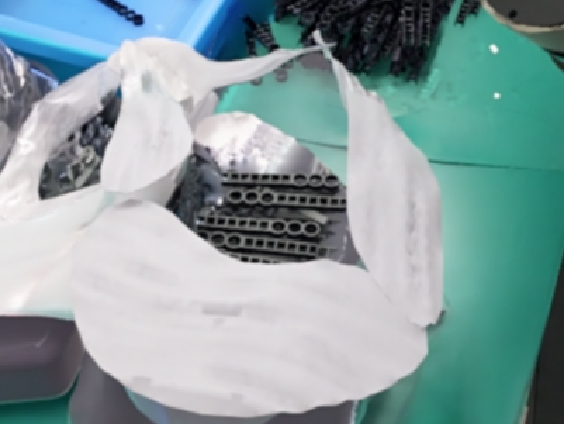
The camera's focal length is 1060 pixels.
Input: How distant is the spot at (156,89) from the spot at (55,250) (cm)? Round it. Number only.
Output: 11
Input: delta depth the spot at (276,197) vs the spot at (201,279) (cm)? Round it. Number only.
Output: 9
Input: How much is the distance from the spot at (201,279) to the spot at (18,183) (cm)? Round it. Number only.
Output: 19
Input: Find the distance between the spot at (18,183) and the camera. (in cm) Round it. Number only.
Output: 65
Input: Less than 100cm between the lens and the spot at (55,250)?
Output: Yes
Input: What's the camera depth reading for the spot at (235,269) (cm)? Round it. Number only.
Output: 52
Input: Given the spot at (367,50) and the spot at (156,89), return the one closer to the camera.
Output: spot at (156,89)
